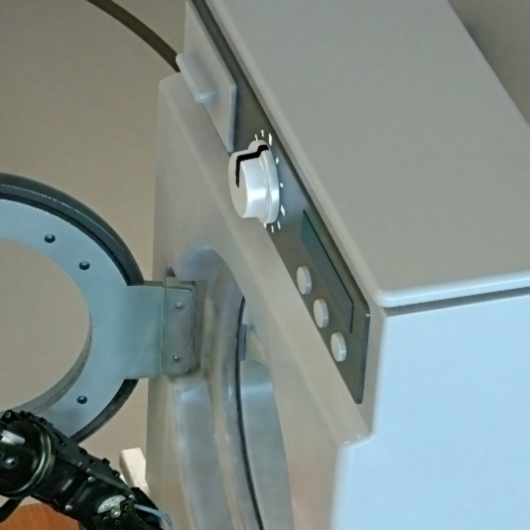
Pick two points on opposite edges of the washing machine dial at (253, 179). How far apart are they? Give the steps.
Real span ≈ 4.5 cm
Endpoints: (250, 143), (257, 217)
Span in pixels = √((257 - 250)² + (217 - 143)²) = 74 px
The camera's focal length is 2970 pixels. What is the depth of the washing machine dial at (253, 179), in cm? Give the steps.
Distance = focal length · real span / span in pixels = 2970 · 4.5 / 74 = 180.6 cm
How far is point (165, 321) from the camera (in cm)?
199.1
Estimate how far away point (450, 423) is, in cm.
167.3
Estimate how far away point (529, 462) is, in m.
1.714
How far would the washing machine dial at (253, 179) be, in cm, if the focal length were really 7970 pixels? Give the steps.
Distance = focal length · real span / span in pixels = 7970 · 4.5 / 74 = 484.7 cm
